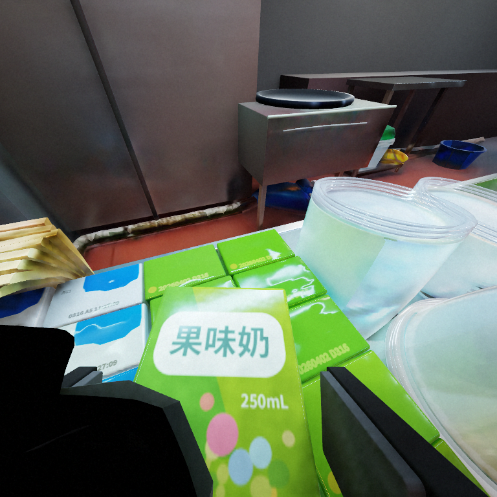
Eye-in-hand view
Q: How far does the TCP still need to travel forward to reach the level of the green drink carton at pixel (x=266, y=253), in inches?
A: about 4.1in
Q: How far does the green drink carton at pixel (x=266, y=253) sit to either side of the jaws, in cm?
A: 3.6cm to the right
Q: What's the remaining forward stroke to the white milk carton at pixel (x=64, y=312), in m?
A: about 0.067m
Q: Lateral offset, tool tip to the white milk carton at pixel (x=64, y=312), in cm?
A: 11.5cm to the left
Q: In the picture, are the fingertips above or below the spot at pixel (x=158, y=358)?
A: below
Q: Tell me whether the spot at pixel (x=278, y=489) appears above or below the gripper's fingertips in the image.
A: below
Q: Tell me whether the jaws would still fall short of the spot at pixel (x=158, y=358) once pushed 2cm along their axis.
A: nope
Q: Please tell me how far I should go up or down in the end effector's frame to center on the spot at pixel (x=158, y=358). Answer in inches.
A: 0.5in up
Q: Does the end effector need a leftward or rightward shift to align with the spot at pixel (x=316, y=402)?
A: right
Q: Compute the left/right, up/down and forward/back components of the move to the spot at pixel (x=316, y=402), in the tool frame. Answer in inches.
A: 2.0in to the right; 0.8in down; 1.4in forward
